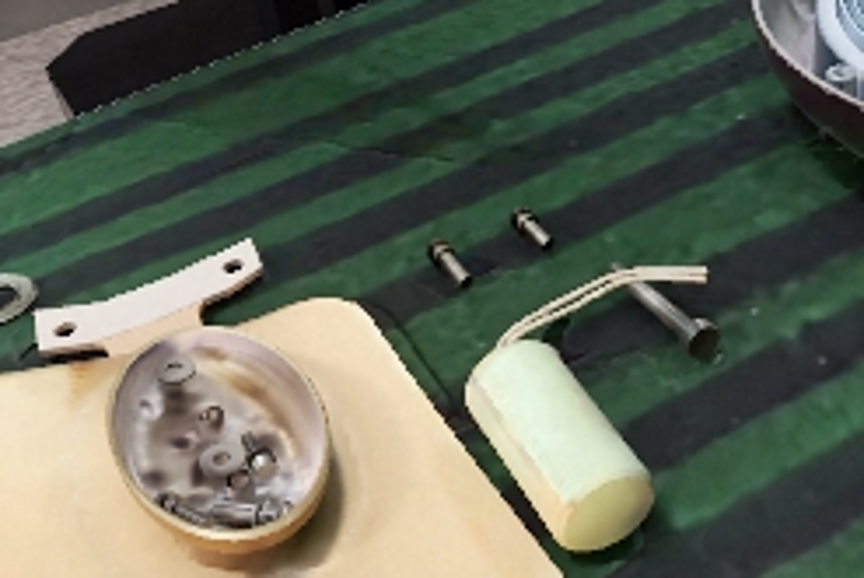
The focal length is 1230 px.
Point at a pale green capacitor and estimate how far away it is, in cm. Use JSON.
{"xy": [589, 485], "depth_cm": 28.4}
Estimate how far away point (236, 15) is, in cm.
160.0
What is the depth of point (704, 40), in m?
0.485
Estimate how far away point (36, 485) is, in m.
0.316
